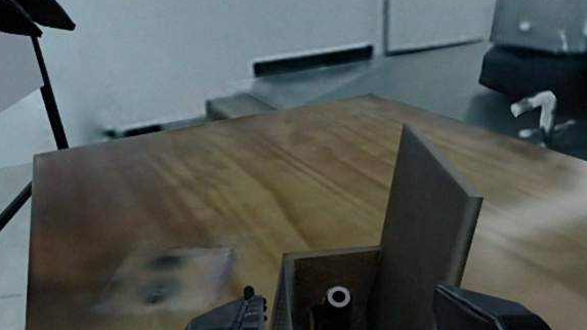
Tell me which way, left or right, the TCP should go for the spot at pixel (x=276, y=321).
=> left
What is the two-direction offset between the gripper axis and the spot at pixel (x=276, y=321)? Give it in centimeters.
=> left by 1.6, down by 9.3
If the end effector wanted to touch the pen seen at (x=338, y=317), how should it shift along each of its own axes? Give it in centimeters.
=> right by 0.5, down by 3.7, forward by 4.6
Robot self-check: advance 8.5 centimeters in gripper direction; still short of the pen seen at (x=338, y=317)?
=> No
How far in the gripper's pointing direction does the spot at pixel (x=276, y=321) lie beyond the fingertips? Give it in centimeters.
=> 12.2
